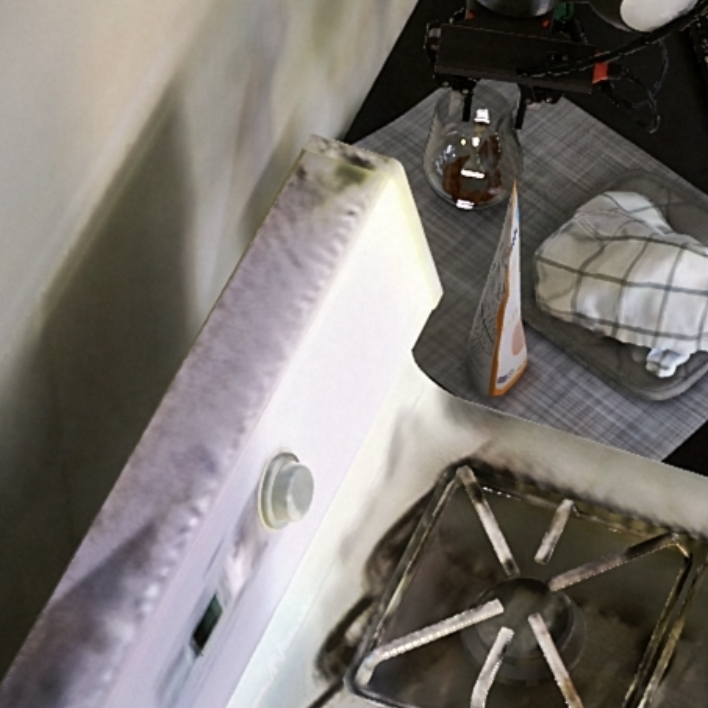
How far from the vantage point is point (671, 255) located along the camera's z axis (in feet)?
10.517

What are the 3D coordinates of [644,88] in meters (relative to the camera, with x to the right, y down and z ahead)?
(0.243, -0.222, 3.055)

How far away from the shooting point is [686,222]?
335.1 cm

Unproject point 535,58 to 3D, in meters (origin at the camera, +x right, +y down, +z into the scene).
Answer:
(0.151, -0.246, 3.045)

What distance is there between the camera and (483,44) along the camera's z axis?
3047mm

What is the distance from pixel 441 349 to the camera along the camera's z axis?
327.6 centimetres

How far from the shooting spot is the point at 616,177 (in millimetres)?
3389

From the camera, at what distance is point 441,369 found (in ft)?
10.701

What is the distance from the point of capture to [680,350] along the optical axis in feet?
10.624

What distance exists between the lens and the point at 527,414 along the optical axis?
3230 millimetres
